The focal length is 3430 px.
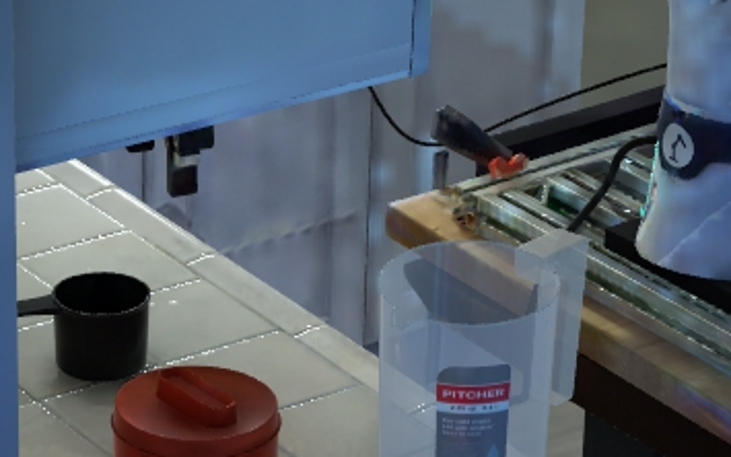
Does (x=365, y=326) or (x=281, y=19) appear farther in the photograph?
(x=365, y=326)

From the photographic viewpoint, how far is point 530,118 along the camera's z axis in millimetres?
4514

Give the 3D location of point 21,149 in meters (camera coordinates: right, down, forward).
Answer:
(-0.184, -0.042, 1.832)

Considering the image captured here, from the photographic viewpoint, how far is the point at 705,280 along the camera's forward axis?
2902mm

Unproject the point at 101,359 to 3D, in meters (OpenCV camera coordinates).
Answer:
(-0.202, 0.100, 2.626)

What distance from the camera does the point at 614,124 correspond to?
322.8 cm

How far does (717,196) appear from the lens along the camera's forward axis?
2.883 m

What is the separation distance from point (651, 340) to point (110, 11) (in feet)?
3.856

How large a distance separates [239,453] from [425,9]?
1.894 feet

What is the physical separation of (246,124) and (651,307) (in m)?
1.352

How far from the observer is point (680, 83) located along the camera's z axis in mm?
2869

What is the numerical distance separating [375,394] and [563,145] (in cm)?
62.0

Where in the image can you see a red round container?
(204, 435)

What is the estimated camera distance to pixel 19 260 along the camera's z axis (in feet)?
9.297

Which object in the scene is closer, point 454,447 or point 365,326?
point 454,447

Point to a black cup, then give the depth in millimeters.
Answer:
(110, 332), 2616 millimeters

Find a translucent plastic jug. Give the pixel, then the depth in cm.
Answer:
(480, 445), 233.5 cm

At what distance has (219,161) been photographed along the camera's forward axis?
13.848ft

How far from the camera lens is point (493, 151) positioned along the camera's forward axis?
3.130 m

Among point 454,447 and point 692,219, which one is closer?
point 454,447
